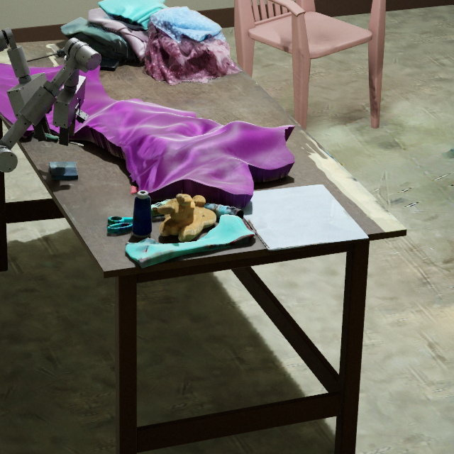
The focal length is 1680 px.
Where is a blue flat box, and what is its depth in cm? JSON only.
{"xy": [60, 170], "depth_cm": 478.1}
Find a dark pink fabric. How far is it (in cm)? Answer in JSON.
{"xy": [173, 64], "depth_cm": 546.9}
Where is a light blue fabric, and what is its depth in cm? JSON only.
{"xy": [171, 23], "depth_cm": 552.7}
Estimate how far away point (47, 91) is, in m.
4.546
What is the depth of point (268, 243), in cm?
441.8
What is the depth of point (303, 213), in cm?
458.6
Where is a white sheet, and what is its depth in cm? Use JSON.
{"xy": [290, 218], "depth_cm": 455.6}
